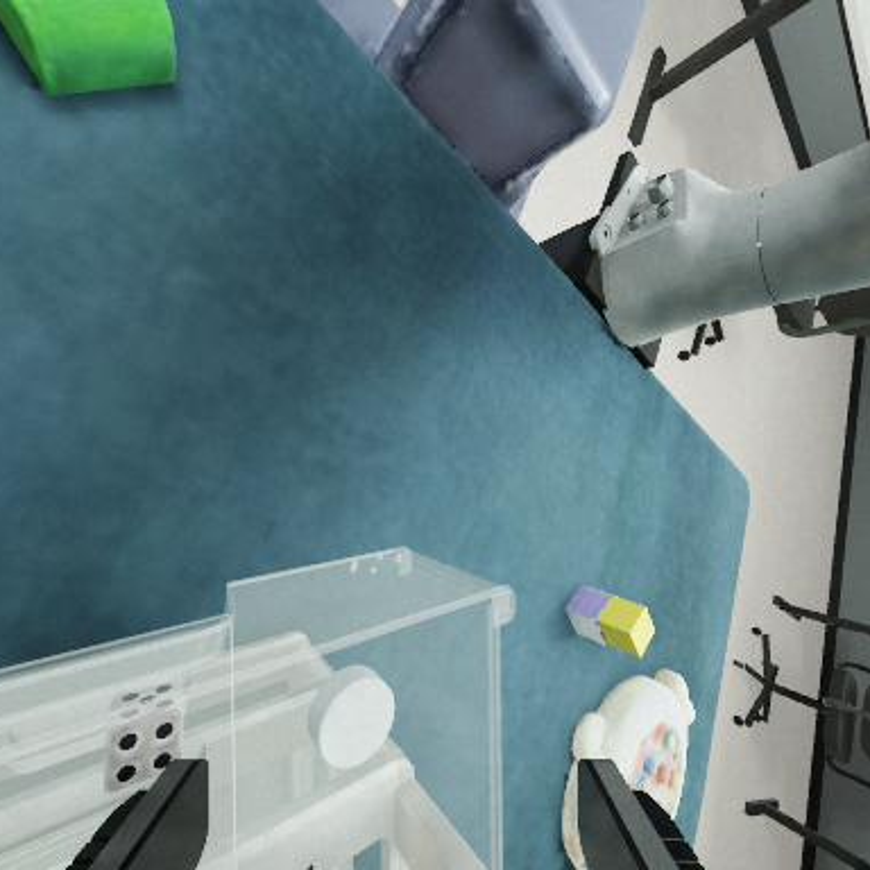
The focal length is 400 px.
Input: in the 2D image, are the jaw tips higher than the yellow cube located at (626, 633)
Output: No.
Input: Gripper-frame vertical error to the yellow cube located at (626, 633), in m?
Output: Down by 0.102 m.
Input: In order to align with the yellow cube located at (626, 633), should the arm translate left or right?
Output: Right.
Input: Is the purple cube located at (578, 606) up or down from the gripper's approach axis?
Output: Down.
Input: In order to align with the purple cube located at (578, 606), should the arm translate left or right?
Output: Right.
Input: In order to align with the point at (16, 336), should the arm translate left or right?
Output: Left.
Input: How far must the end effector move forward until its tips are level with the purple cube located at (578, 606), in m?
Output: 0.330 m.
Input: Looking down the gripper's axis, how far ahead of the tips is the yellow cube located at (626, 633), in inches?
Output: 11.1 in.
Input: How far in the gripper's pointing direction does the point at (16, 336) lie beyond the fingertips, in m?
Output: 0.093 m.
